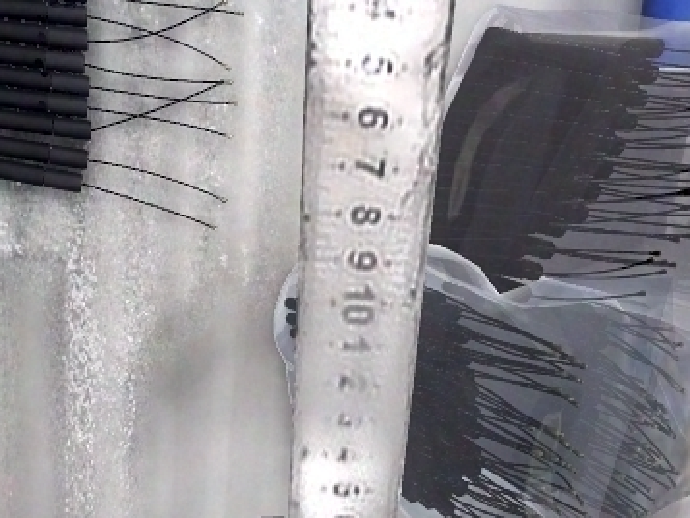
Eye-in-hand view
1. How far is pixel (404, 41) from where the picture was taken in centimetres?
It's 13.7 centimetres away.
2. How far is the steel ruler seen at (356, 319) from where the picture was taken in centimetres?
It's 15.2 centimetres away.
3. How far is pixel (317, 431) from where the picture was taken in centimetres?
It's 16.0 centimetres away.
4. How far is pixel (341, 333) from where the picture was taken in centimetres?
It's 15.3 centimetres away.
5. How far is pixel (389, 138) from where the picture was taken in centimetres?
It's 14.2 centimetres away.
